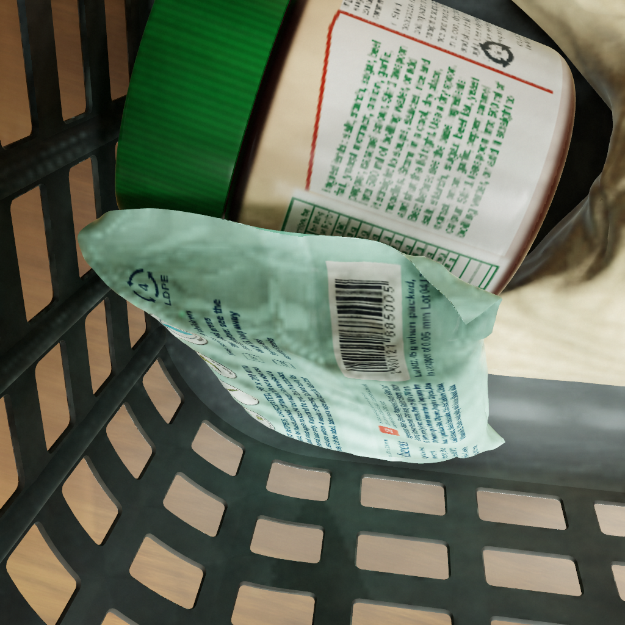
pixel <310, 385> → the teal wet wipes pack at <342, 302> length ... 46mm.
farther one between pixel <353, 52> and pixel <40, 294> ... Pixel <40, 294>.
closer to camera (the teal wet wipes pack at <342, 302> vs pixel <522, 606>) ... The teal wet wipes pack at <342, 302>.
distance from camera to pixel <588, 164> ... 200mm.
